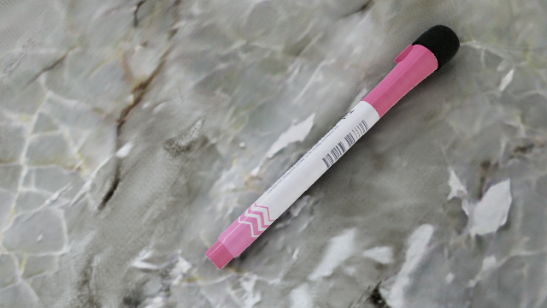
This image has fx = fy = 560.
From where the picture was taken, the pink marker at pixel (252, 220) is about 0.218 meters away.
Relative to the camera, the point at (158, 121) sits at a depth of 0.247 meters.
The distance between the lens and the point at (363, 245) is 0.223 meters.
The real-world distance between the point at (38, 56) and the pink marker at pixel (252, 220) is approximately 0.132 meters.
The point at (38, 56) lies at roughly 0.263 meters from the camera.
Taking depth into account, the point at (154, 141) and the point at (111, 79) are 0.038 meters apart.
